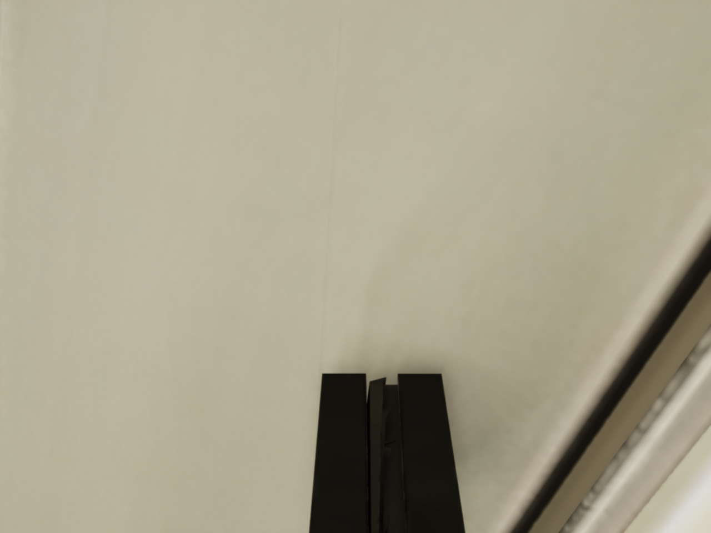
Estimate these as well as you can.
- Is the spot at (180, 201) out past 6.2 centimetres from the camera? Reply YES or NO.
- YES.
